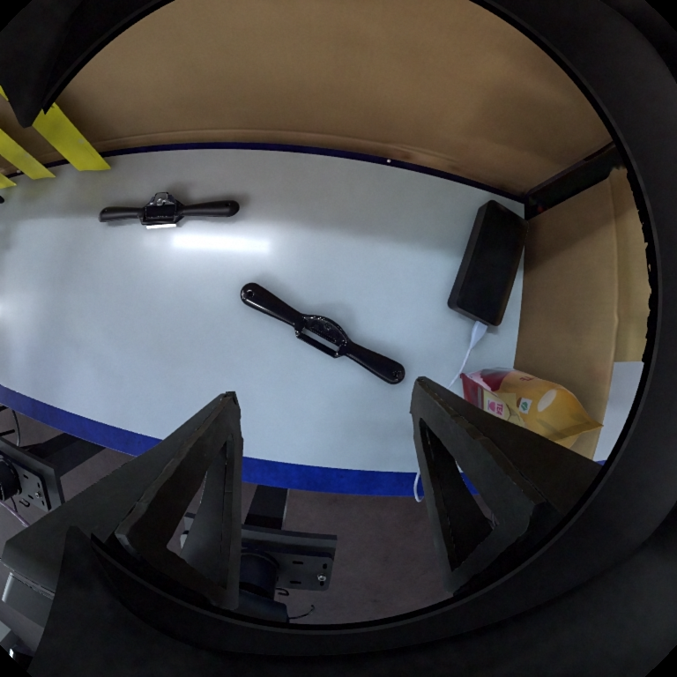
How far does the point at <331, 212> lie from the point of view of this shot? Measure in centimeters.
34.9 cm
What's the camera's distance to the black spokeshave seen at <164, 209>? Measure in centimeters.
32.2 cm
How far off is the point at <352, 100> from the yellow card seen at <78, 147>? Measure in centimeters.
36.1 cm
What's the z-distance of the yellow card seen at <78, 147> from the camera? Measure in centimeters.
26.0 cm
